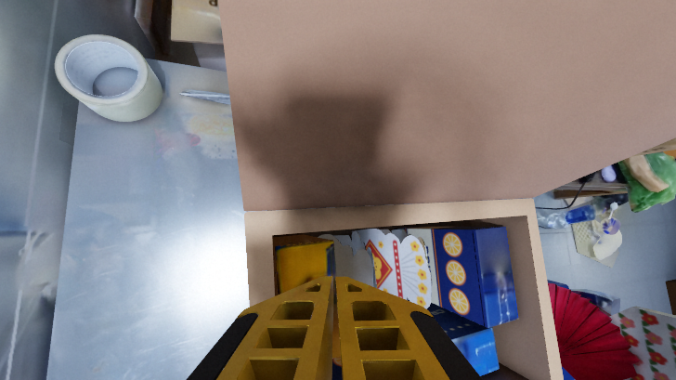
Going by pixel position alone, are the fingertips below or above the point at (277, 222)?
Below.

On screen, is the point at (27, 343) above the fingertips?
No.

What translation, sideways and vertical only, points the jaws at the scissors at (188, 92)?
23.0 centimetres to the left and 7.0 centimetres up.

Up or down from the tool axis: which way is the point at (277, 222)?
Down.

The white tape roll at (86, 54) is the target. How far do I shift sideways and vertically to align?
32.8 centimetres to the left and 11.5 centimetres up.

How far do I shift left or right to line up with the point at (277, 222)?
4.4 centimetres to the left.

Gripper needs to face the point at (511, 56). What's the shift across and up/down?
6.6 centimetres to the right and 8.5 centimetres up.

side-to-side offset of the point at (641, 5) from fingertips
10.1 centimetres to the right.

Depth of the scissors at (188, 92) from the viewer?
Around 35.9 centimetres.

